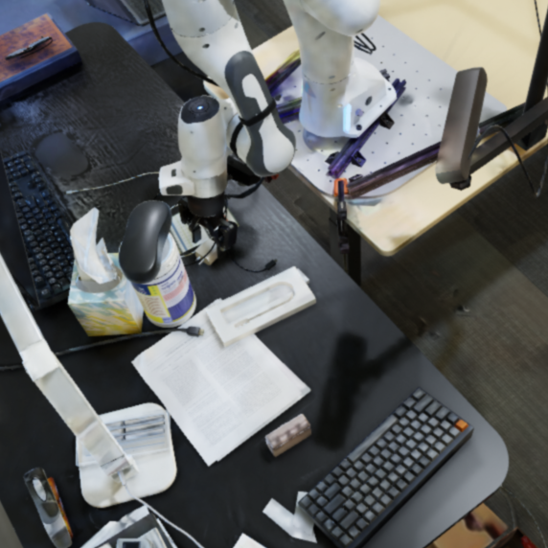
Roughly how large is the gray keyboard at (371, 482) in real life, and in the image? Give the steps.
True size ≈ 30.6 cm
Endpoints: (322, 532), (447, 407)
Size in the image = sqrt((447 - 322)^2 + (532 - 407)^2) = 177 px
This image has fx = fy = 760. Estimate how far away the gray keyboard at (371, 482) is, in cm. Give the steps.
Depth = focal length * true size / size in the image = 760 * 30.6 / 177 = 131.4 cm
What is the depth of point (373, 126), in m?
1.700
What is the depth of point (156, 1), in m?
2.557
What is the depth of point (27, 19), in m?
2.594
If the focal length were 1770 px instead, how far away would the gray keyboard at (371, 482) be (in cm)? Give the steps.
Depth = focal length * true size / size in the image = 1770 * 30.6 / 177 = 306.0 cm
